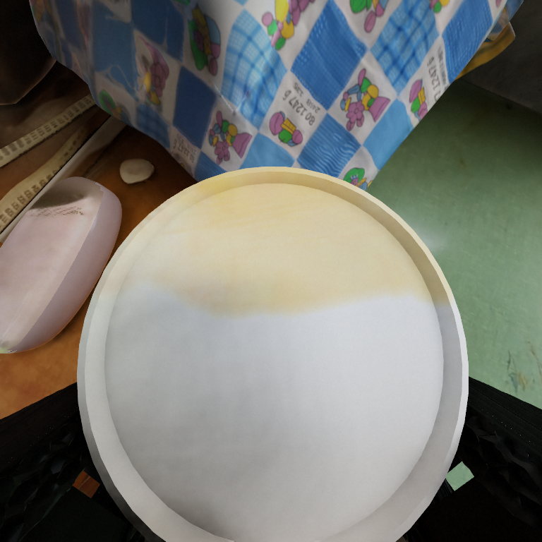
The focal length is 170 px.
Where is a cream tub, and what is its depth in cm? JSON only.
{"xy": [255, 336], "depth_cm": 3.9}
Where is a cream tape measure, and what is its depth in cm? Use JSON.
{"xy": [34, 186], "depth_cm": 22.5}
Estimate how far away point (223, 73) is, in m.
0.123
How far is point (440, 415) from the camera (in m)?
0.036
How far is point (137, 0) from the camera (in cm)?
11.9
